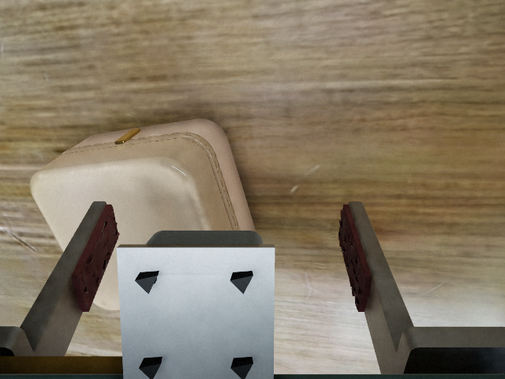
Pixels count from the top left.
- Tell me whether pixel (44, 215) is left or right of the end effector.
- Left.
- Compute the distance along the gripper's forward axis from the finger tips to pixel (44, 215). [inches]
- Around 1.9 inches.
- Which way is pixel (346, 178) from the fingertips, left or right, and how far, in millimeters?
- Right by 59 millimeters.
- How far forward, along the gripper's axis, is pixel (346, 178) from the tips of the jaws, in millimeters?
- Around 56 millimeters.
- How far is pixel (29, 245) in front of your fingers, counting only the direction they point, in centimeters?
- Around 11.4 centimeters.
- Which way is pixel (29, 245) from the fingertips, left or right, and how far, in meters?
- Left by 0.159 meters.
